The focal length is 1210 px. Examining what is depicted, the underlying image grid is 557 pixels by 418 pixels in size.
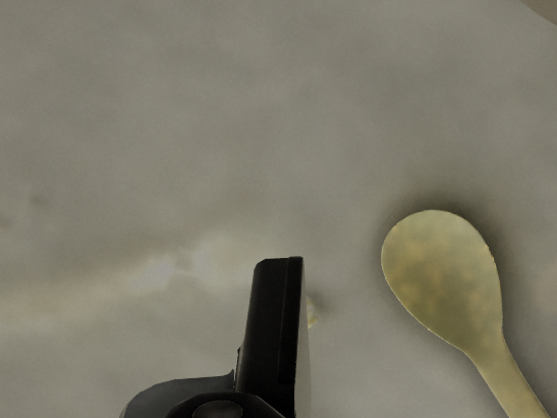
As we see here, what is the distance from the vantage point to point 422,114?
0.395 m

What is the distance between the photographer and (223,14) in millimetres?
399

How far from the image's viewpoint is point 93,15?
1.339 ft

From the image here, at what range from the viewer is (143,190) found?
0.417 metres

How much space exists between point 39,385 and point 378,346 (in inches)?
4.85

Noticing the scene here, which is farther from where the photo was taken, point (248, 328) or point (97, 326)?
point (97, 326)

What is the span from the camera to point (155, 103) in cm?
41.0

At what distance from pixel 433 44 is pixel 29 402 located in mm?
192

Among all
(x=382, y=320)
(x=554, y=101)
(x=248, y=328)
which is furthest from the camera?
(x=382, y=320)

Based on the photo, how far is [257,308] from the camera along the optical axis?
0.473ft

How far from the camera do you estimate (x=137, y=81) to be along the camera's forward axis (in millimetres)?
410

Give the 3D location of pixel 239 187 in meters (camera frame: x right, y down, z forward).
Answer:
(-0.013, -0.007, 0.411)

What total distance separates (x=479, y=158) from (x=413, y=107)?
2.7 centimetres

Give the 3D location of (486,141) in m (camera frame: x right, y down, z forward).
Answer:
(0.068, -0.022, 0.393)

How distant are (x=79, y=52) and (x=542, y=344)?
18.3cm

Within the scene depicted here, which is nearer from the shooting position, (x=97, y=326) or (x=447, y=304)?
(x=447, y=304)

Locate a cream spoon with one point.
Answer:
(431,253)

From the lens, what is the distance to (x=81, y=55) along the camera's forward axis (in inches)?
16.21
